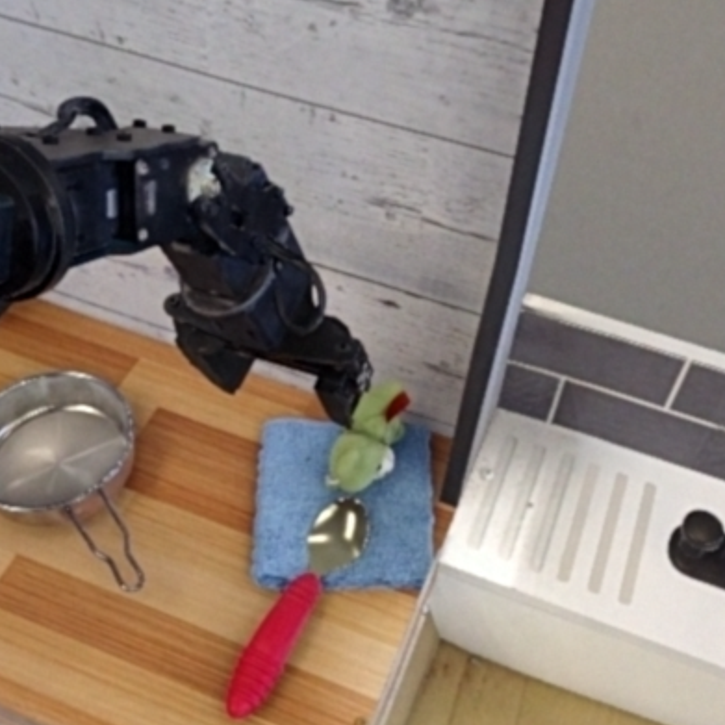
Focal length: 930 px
How far from the silver metal pot at x=6, y=458 is the spoon at x=351, y=521? Answer in m. Just the number.
=> 0.212
Calculate the distance from the green plush toy at x=358, y=466 to pixel x=17, y=241. Answer in m. Just the number.
=> 0.297
What's the z-distance of the green plush toy at x=358, y=466 from the camera? Answer in m. Just the number.
=> 0.524
What is the direct line distance between pixel x=271, y=505 and pixel x=132, y=457? Answer in m. Just the number.
=> 0.092
Measure how far pixel x=119, y=555 and pixel x=234, y=638 are from each other. Answer in m. Just the number.
=> 0.084
Now find how far pixel x=240, y=618 is from pixel x=321, y=384. Answer in m. Just the number.
=> 0.164
